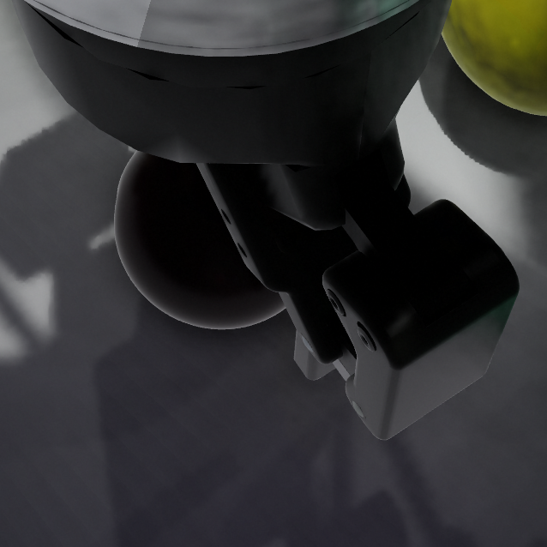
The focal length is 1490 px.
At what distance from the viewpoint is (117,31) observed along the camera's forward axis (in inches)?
7.29

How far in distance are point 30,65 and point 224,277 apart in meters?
0.102

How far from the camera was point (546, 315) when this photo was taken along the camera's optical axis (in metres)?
0.393

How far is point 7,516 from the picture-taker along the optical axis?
0.375 meters

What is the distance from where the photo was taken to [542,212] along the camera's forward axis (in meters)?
0.402

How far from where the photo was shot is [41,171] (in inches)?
15.87

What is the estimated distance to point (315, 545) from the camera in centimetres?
37.4

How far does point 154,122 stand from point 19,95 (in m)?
0.189

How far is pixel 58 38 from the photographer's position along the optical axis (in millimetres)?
217

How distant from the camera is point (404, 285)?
0.828 feet

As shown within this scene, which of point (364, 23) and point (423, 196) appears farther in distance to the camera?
point (423, 196)

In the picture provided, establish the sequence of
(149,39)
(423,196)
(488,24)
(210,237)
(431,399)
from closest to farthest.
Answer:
(149,39), (431,399), (210,237), (488,24), (423,196)

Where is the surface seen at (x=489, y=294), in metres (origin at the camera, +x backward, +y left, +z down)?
(-0.252, -0.036, 0.004)

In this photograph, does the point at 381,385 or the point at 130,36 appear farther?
the point at 381,385

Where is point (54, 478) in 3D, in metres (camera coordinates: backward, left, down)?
(-0.378, 0.055, 0.052)

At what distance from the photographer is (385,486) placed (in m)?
0.378

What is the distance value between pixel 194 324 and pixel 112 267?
1.55 inches

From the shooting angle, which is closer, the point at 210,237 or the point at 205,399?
the point at 210,237

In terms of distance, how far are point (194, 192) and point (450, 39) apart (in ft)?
0.285

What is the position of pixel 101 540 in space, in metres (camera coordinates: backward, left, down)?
(-0.373, 0.043, 0.067)

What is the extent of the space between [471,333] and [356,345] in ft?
0.069

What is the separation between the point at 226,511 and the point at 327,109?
0.566 feet

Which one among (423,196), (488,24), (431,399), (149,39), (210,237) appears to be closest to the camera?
(149,39)
